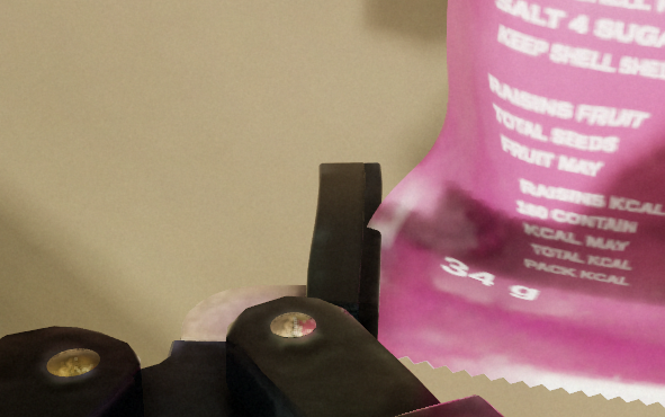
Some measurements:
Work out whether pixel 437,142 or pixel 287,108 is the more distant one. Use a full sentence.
From the camera's viewpoint, the farther of pixel 437,142 and pixel 287,108 is pixel 287,108.
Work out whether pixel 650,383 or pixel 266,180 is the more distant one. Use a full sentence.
In this photo, of pixel 650,383 and pixel 266,180, the more distant one is pixel 266,180.
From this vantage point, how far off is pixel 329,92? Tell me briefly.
The scene depth at pixel 329,92 is 30.0cm.
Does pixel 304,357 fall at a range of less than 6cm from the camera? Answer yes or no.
No
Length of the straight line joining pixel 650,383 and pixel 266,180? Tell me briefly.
The distance separating pixel 650,383 and pixel 266,180 is roughly 18.5cm.
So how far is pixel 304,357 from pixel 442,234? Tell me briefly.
Straight-line distance, pixel 304,357 to pixel 442,234: 2.7cm.
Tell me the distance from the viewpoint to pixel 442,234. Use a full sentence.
Seen from the camera, pixel 442,234 lies at a depth of 13.5cm.
